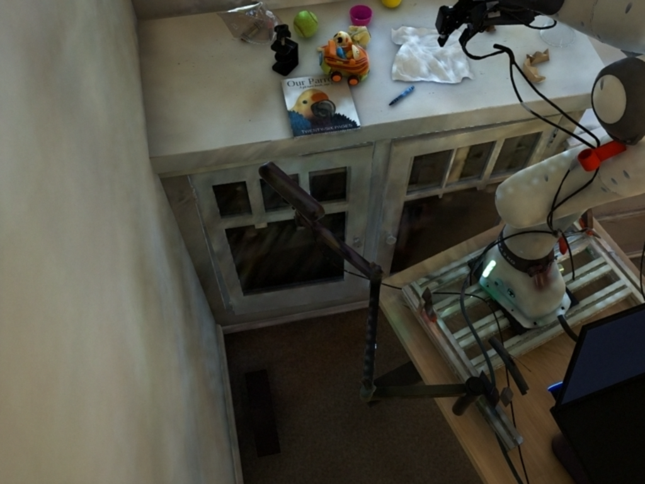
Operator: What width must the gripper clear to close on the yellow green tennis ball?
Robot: 0.2 feet.
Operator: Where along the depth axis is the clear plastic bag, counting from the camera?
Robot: 5.0 feet.
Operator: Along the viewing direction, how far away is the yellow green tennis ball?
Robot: 5.2 feet.
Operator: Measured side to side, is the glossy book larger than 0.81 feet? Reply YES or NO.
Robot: NO.
